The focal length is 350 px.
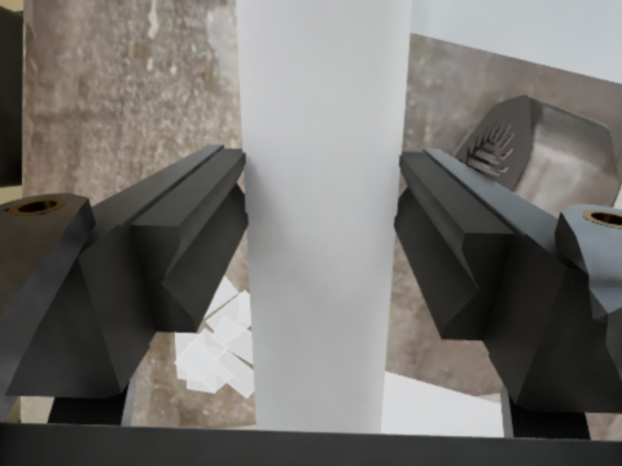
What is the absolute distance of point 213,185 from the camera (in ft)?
0.235

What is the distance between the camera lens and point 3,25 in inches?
10.62

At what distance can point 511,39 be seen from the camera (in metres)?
0.210

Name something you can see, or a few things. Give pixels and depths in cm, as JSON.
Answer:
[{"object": "heaped white cutting", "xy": [198, 354], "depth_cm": 27.2}]

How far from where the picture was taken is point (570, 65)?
0.209m

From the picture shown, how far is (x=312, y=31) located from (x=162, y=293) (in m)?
0.075

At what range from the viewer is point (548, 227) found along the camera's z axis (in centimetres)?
5.2

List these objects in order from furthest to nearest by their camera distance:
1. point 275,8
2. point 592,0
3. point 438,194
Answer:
point 592,0 > point 275,8 > point 438,194

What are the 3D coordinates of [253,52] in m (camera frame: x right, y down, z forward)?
(-0.015, -0.048, 0.093)

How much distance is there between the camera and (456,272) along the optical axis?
65mm

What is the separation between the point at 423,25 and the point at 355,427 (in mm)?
222

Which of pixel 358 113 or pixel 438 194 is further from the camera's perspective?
pixel 358 113

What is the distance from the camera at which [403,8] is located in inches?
3.51

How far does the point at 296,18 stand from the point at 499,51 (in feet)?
0.587

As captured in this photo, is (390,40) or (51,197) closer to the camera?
(51,197)

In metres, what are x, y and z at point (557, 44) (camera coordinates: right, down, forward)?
(0.148, -0.113, 0.208)

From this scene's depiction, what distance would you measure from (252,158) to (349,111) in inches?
1.18

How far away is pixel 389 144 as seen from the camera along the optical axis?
0.098 metres
